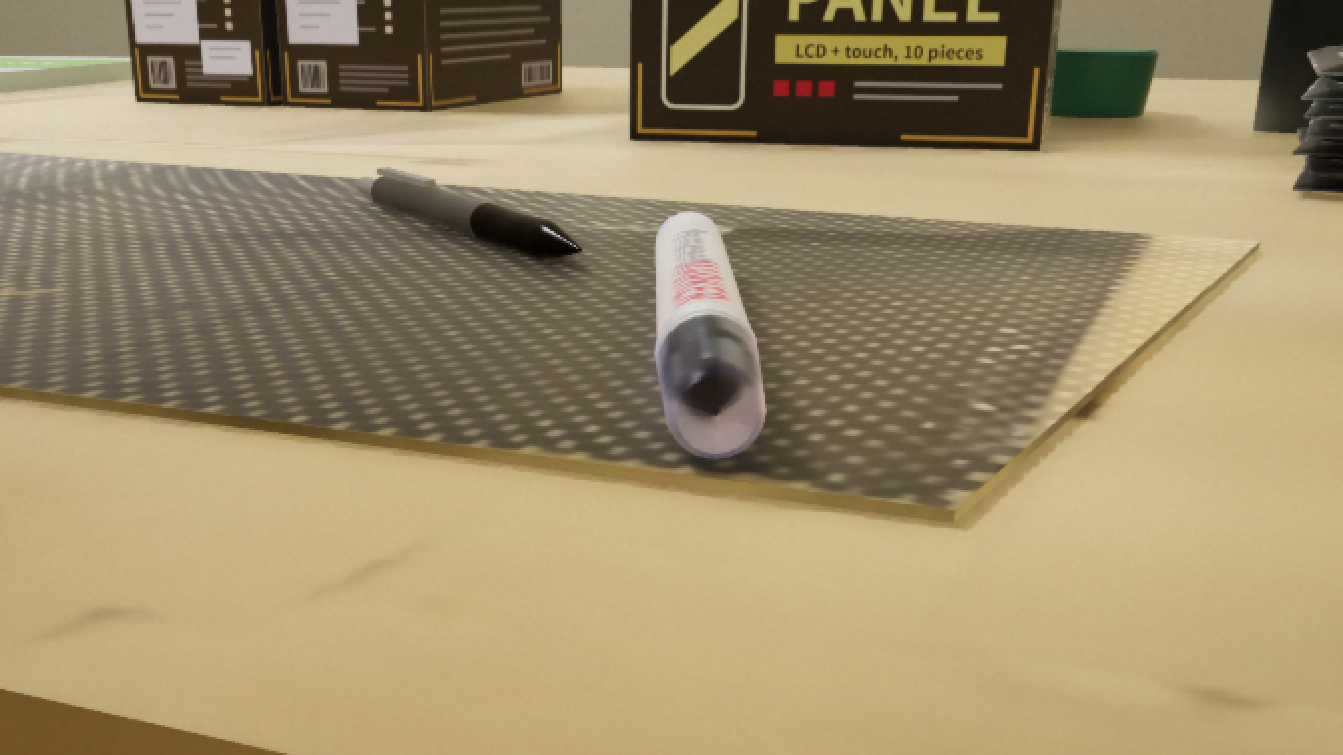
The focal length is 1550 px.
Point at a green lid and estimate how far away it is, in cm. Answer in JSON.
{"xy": [1117, 77], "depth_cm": 77.2}
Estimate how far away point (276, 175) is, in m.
0.548
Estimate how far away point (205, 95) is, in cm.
88.6
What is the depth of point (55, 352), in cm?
28.7
